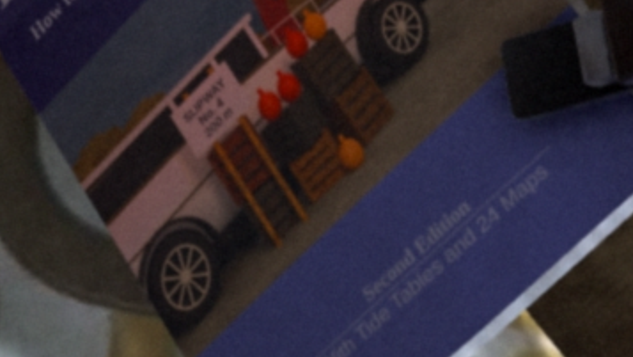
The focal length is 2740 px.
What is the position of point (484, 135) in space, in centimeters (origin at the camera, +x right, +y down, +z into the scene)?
(4.5, -1.1, 72.8)

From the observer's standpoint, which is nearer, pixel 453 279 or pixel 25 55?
pixel 453 279

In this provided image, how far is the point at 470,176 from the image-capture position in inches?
28.70

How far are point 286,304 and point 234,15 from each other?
0.275 ft

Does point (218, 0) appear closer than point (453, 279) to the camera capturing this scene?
No

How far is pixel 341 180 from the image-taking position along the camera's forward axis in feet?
2.47

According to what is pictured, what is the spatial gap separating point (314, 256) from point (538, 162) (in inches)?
2.91

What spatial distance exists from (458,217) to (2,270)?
0.18 m

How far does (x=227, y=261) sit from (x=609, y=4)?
0.15m

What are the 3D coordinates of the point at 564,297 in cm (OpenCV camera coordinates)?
(9.4, 4.5, 103.4)

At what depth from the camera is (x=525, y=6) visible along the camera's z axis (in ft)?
2.37

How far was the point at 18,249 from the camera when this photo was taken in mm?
851

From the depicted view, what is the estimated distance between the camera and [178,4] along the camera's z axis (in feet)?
2.58

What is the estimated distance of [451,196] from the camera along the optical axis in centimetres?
73.2

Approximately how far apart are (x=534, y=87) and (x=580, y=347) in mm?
331

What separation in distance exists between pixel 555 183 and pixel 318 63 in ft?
0.27

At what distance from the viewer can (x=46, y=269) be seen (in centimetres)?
84.3

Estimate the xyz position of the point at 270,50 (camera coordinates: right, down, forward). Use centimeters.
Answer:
(-1.3, -3.6, 76.8)

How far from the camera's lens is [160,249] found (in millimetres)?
787

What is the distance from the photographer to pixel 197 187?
78.0cm
